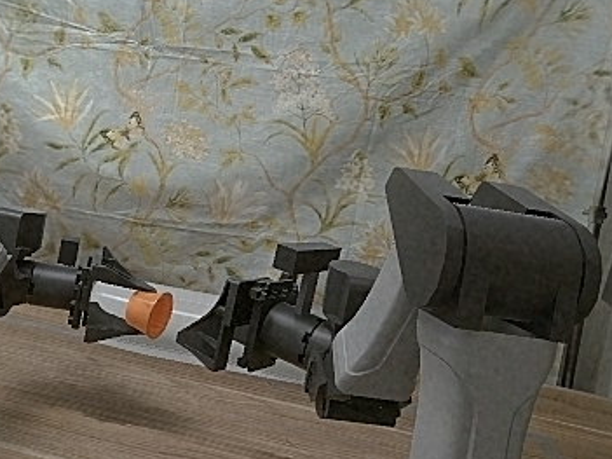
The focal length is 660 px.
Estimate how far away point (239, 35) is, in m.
1.27
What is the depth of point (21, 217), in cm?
81.2
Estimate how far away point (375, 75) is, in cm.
125.2
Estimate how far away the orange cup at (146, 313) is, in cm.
81.7
